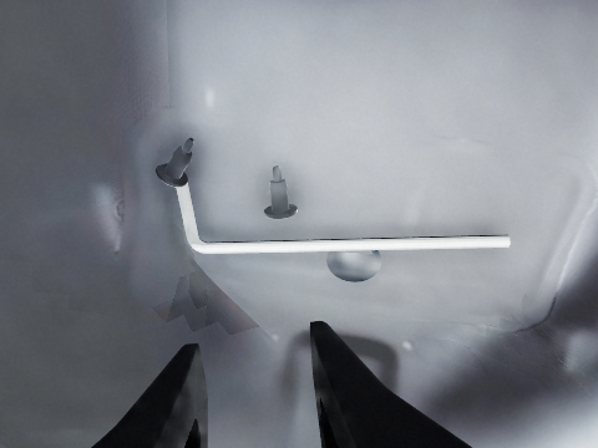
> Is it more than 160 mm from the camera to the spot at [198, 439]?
No
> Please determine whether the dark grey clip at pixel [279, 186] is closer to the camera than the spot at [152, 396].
No
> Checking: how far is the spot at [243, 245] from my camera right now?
202 mm
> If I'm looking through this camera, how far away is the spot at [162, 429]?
77 mm
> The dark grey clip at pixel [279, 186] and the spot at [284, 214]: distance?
10 mm
